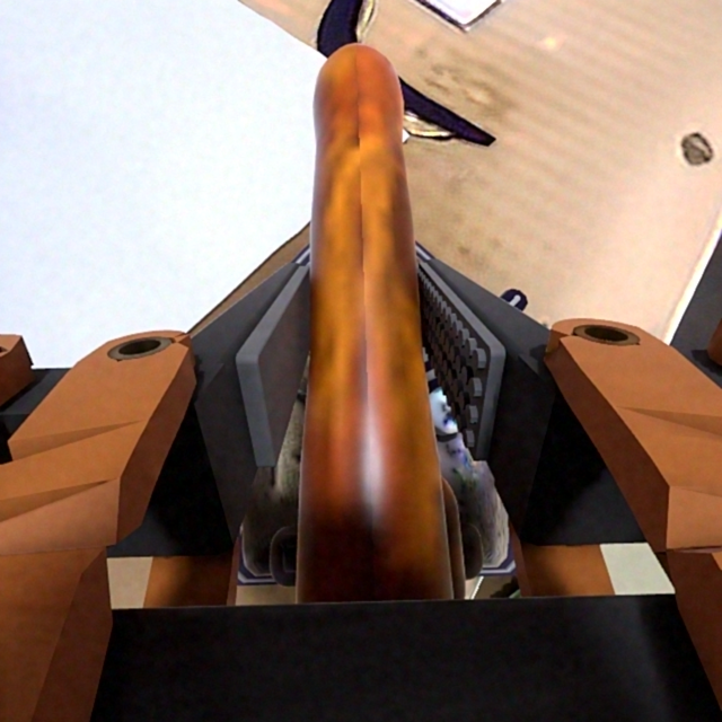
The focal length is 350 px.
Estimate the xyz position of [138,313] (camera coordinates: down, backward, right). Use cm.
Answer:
(-2.9, -21.3, -13.4)

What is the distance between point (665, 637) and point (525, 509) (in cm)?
2.8

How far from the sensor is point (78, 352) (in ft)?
0.680

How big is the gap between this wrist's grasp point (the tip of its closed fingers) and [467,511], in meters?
0.096

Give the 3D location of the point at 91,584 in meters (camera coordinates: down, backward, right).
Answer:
(0.010, -0.016, -0.012)

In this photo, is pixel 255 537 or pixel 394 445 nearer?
pixel 394 445

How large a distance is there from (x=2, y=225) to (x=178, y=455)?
0.996 ft

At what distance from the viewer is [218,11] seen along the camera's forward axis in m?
0.273

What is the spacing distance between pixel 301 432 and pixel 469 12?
0.329m

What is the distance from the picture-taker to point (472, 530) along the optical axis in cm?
13.7

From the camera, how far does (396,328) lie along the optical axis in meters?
0.078

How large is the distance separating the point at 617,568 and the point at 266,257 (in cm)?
23.8

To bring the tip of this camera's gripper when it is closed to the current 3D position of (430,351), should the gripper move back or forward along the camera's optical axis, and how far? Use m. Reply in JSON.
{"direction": "back", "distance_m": 0.022}

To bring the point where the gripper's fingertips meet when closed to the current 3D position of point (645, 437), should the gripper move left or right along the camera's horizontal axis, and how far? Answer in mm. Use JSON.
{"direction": "right", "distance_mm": 17}

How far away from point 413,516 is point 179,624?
51mm

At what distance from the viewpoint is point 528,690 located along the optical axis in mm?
15

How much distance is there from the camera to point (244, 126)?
24.5 centimetres

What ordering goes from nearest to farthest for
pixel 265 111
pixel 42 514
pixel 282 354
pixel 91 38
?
pixel 42 514 → pixel 282 354 → pixel 265 111 → pixel 91 38

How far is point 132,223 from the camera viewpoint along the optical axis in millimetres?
228

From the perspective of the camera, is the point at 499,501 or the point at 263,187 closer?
the point at 499,501

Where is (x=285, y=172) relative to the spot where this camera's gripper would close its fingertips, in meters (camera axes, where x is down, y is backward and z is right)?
(-0.107, -0.127, -0.051)

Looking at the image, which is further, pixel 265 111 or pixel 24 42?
pixel 24 42

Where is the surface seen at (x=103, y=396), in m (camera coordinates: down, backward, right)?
(0.003, -0.029, -0.021)

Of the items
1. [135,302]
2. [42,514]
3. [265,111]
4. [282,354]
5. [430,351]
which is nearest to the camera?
[42,514]

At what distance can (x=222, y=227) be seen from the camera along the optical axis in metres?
0.226

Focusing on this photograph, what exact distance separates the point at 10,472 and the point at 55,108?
0.358 metres

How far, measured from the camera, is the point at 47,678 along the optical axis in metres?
0.012
